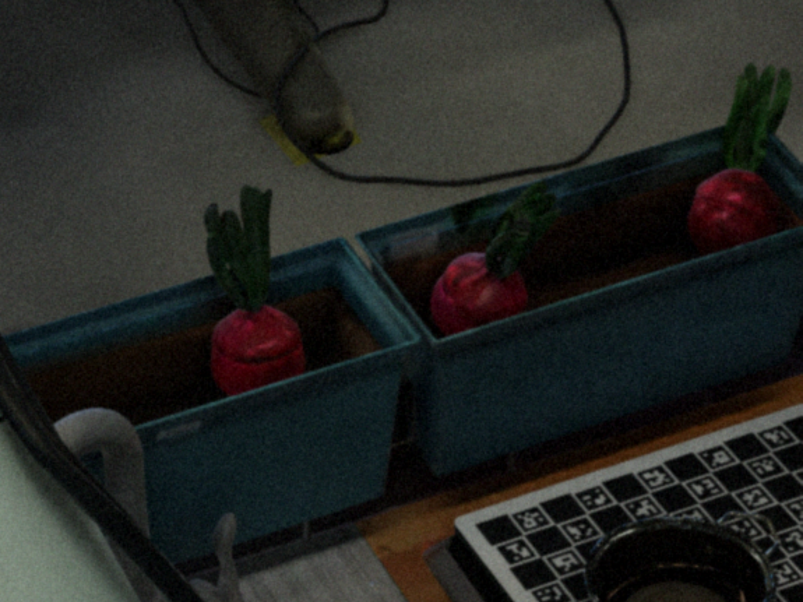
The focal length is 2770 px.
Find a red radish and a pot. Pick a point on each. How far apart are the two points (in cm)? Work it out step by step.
Red radish: at (729, 197), depth ≈ 156.0 cm
Pot: at (638, 588), depth ≈ 148.6 cm
Gap across the image ≈ 22.0 cm
Depth gap = 156.0 - 148.6 = 7.4 cm
Straight-line distance = sqrt(gap across the image^2 + depth gap^2) = sqrt(22.0^2 + 7.4^2) = 23.2 cm
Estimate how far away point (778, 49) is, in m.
2.987
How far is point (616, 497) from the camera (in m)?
1.547
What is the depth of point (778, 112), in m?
1.616
